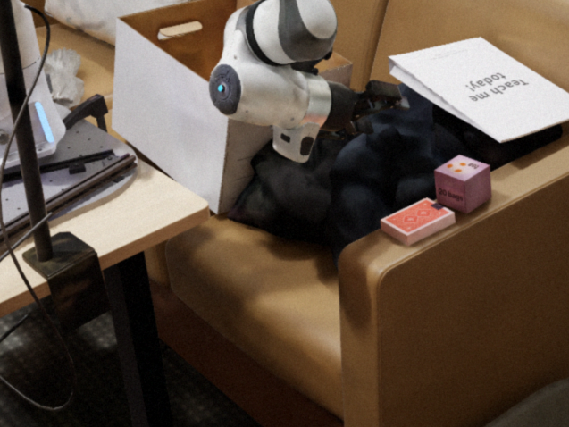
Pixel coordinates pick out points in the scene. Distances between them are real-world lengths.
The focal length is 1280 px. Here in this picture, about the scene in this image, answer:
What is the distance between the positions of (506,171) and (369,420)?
0.466 m

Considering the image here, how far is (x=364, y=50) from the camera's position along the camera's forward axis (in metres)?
2.685

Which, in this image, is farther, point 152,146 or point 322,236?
point 152,146

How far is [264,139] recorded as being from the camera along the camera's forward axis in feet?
8.188

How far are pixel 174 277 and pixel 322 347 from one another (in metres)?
0.468

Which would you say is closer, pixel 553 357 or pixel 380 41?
pixel 553 357

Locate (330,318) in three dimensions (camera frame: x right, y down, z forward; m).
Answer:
(0.078, 0.180, 2.205)

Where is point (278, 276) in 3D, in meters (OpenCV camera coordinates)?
(-0.011, 0.114, 2.329)

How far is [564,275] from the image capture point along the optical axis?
86.17 inches

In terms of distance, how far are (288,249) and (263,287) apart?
0.110 metres

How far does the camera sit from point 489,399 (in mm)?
2195

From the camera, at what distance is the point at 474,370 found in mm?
2136

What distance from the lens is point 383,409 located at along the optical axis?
203.0 centimetres

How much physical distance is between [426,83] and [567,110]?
0.803ft

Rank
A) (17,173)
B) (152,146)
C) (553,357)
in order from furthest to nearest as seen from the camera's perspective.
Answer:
(152,146) → (553,357) → (17,173)

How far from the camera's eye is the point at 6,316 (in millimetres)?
3118

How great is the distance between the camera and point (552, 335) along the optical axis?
2.237 meters
